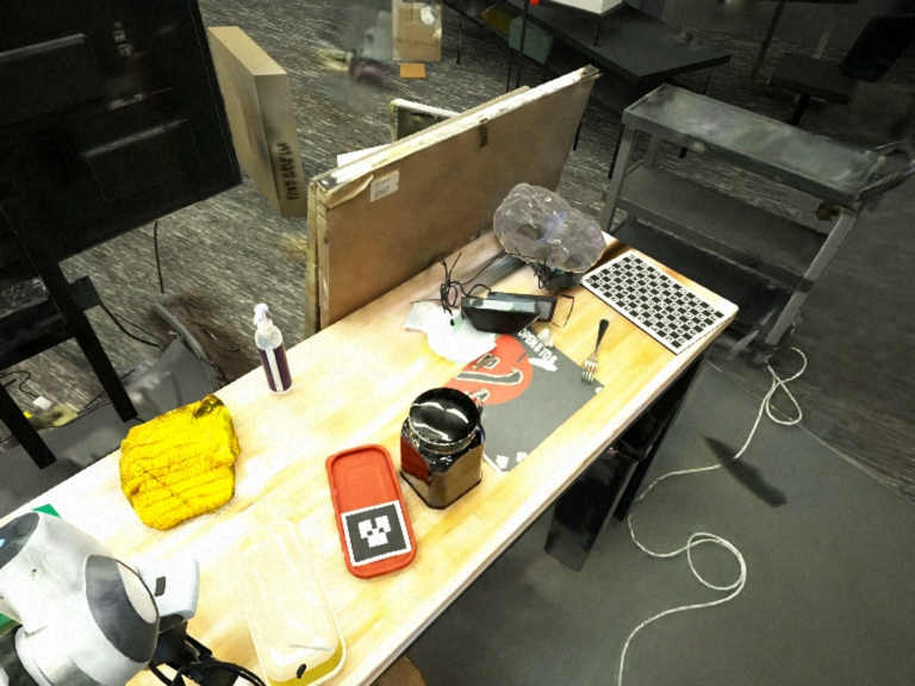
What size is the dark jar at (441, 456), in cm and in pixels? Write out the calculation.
Actual size ≈ 21.2 cm
Edges: (440, 509), (444, 387)
Size in the image = √((444 − 440)² + (509 − 387)²) = 122 px
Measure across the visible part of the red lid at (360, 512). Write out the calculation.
Actual size ≈ 11.6 cm
Edges: (335, 519), (405, 502)
Size in the image = √((405 − 335)² + (519 − 502)²) = 72 px
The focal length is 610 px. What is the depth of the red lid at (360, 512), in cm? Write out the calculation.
Depth = focal length × actual size ÷ size in the image = 610 × 11.6 ÷ 72 = 98.3 cm
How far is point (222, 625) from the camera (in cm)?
89.4
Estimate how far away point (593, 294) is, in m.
1.430
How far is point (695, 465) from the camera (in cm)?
229.6
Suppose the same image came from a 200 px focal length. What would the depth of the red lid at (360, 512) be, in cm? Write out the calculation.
Depth = focal length × actual size ÷ size in the image = 200 × 11.6 ÷ 72 = 32.2 cm
